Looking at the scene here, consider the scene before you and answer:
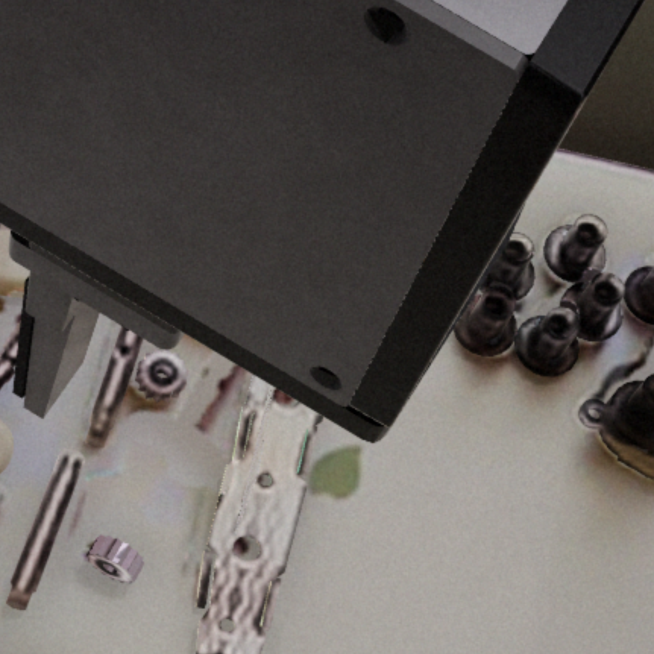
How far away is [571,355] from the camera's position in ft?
1.33

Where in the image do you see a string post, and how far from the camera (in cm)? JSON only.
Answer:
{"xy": [105, 401], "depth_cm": 37.8}

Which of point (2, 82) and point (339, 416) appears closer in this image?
point (2, 82)

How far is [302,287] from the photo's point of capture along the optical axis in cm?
21.5

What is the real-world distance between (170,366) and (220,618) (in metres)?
0.06

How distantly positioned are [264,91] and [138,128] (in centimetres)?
2.3

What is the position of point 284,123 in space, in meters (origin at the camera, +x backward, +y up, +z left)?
(-0.191, 0.021, 0.004)

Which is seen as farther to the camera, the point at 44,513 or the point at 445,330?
the point at 44,513

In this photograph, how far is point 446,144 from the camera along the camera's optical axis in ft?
0.59

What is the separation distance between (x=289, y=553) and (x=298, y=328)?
0.512 ft

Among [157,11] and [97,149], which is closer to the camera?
[157,11]

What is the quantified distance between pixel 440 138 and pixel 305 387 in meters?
0.06

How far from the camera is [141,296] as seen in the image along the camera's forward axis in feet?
0.78

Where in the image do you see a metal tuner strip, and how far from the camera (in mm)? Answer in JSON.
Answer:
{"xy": [270, 510], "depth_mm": 376}

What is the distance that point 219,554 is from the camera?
1.213 ft

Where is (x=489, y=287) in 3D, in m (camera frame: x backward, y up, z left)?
(-0.398, 0.008, -0.035)

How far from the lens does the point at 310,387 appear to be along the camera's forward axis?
234 mm

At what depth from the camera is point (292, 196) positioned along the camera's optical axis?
20.1 cm

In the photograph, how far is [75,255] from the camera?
23.8 centimetres
